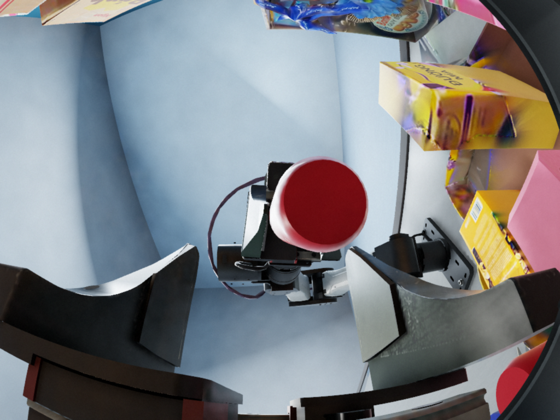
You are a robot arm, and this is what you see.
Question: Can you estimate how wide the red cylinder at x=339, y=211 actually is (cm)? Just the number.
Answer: 5.5

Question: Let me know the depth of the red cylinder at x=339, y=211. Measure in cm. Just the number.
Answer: 14.8

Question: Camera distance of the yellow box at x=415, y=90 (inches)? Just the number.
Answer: 6.6

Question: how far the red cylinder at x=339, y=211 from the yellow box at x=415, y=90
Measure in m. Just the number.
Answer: 0.112

